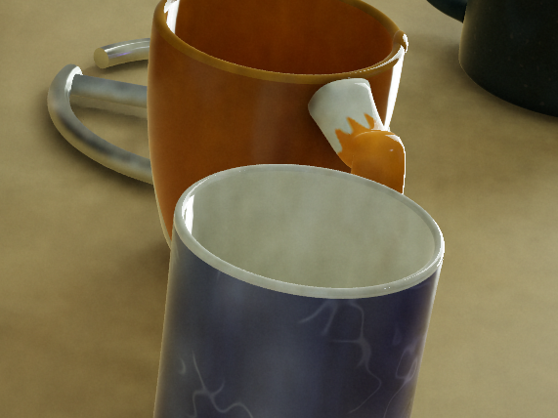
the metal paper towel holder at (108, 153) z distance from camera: 95 cm
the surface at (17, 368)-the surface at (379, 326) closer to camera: The surface at (379, 326)
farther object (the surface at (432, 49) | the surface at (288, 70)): The surface at (432, 49)
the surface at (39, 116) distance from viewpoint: 99 cm
